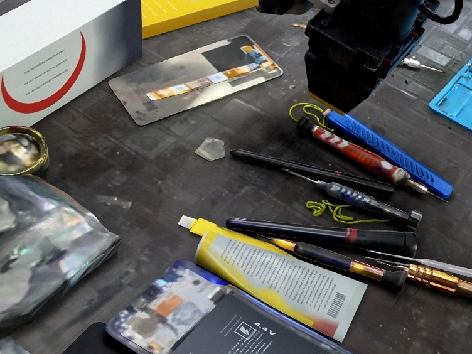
**How much is the distance from the loose phone screen at [193, 70] to the open black phone at [196, 334]? (Unit: centimetres) Roughly is fine.**
approx. 30 cm

**Determine the length of the glue tube at [307, 287]. (Unit: centimetres) Roughly is fine.**
approx. 13 cm

